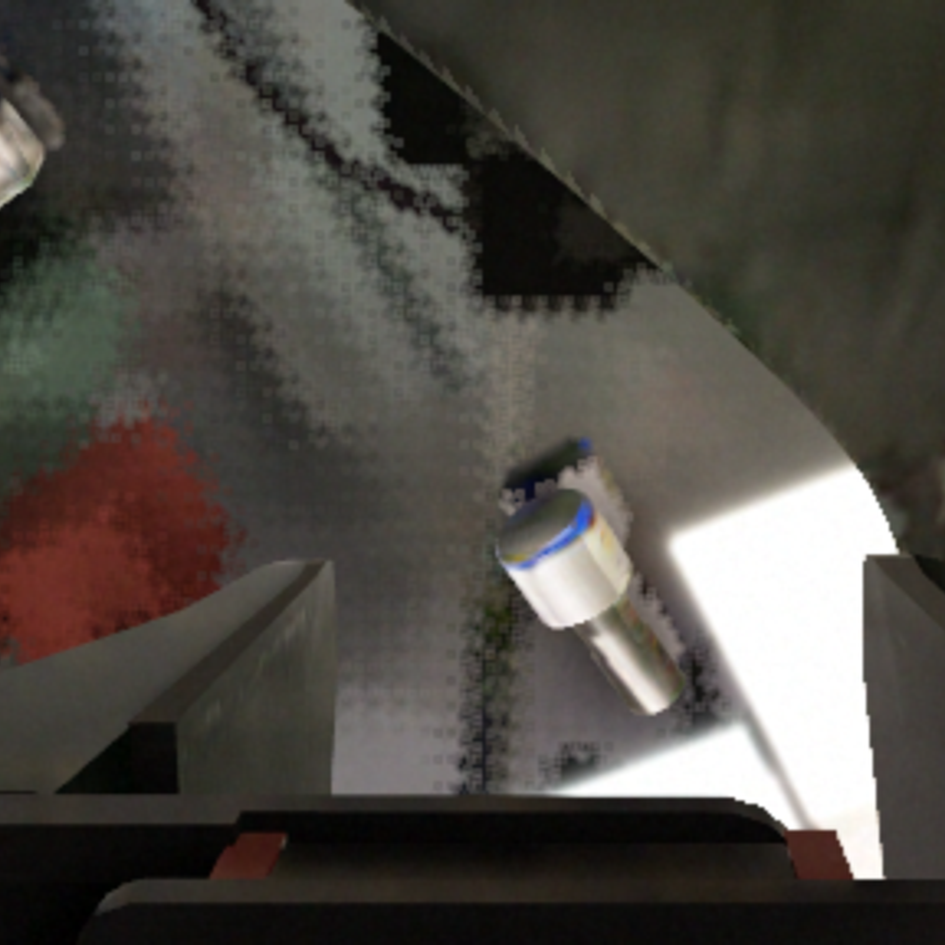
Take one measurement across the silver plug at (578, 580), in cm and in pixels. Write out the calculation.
Real size ≈ 3.8 cm
Opposite edges: (526, 502), (664, 708)
Size in the image = √((664 − 526)² + (708 − 502)²) = 248 px
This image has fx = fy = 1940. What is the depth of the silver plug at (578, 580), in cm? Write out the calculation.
Distance = focal length × real size / size in the image = 1940 × 3.8 / 248 = 29.7 cm
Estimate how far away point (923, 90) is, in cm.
25.2
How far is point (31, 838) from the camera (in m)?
0.10
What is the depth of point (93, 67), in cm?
25.4
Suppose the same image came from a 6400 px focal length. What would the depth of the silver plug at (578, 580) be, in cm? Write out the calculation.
Distance = focal length × real size / size in the image = 6400 × 3.8 / 248 = 98.1 cm
